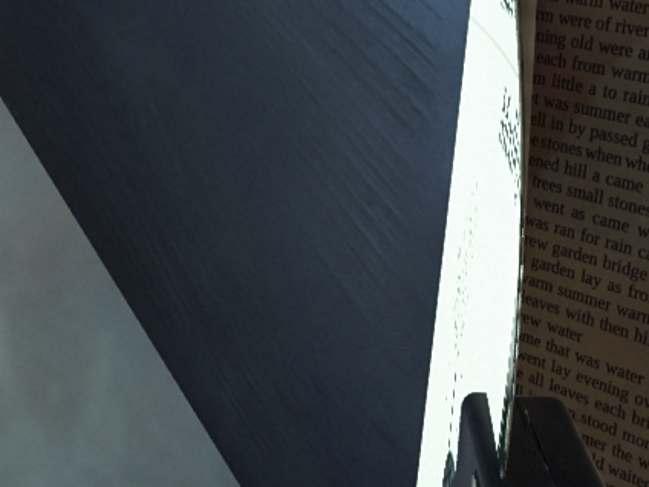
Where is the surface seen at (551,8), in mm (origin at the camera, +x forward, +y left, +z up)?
(214, -41, 43)

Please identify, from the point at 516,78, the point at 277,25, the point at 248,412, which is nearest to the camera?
the point at 516,78

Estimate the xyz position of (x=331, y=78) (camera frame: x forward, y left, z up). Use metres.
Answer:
(0.362, -0.002, 0.051)

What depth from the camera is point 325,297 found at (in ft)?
1.25

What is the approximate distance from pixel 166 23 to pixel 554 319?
253mm

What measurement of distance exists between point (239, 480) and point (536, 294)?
0.782ft

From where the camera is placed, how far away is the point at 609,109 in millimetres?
210

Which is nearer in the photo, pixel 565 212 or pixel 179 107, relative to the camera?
pixel 565 212

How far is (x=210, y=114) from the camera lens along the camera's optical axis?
0.42m

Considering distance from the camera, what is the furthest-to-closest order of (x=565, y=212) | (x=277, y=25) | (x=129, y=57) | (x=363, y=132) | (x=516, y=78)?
(x=129, y=57) → (x=277, y=25) → (x=363, y=132) → (x=565, y=212) → (x=516, y=78)

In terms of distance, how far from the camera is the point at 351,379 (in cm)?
37.6

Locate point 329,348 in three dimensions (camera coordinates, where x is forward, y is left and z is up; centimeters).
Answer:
(38.3, -0.2, -3.4)

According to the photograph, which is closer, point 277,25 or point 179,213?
point 277,25

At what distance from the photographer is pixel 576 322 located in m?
0.22

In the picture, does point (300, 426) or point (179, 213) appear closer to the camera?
point (300, 426)

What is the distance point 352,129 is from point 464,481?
0.690ft

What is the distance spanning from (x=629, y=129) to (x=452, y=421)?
6.0cm

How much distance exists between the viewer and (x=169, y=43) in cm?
43.5

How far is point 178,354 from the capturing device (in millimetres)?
463

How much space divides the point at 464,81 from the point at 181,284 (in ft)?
0.82

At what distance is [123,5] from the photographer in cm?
45.9

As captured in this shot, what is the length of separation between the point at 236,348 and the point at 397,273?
0.10 metres

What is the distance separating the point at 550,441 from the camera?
0.489 feet
